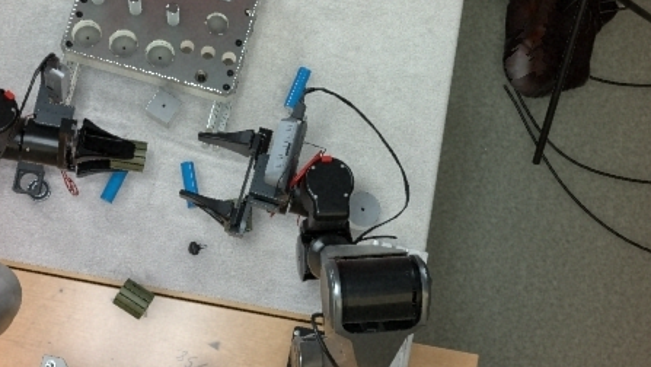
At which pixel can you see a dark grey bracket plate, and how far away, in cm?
(16, 185), 121.4 cm

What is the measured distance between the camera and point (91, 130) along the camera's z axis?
3.607ft

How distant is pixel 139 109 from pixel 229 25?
0.178 metres

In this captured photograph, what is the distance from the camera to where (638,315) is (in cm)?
211.8

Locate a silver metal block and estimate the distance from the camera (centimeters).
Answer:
(168, 105), 124.9 centimeters

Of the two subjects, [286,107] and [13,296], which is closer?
[13,296]

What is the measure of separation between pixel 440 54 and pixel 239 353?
0.535 meters

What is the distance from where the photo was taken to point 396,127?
4.360ft

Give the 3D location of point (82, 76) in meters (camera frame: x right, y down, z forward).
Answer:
(-0.349, -0.154, 1.270)

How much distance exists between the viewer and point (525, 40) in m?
2.102

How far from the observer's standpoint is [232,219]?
1117 millimetres

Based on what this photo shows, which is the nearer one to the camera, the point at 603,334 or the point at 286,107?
the point at 286,107

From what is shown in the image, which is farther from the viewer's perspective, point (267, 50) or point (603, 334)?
point (603, 334)

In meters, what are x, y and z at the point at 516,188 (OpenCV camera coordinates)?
(0.449, 0.012, 2.132)

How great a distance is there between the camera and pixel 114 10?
1.230 meters

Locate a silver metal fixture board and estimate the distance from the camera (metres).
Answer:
(190, 19), 1.245 metres

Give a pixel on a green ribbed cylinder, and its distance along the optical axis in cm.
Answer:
(134, 166), 113.1 cm

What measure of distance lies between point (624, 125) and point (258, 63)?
1.215 m

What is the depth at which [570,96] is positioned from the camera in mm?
2200

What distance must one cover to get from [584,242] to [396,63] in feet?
3.222

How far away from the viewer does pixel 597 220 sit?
214.0cm
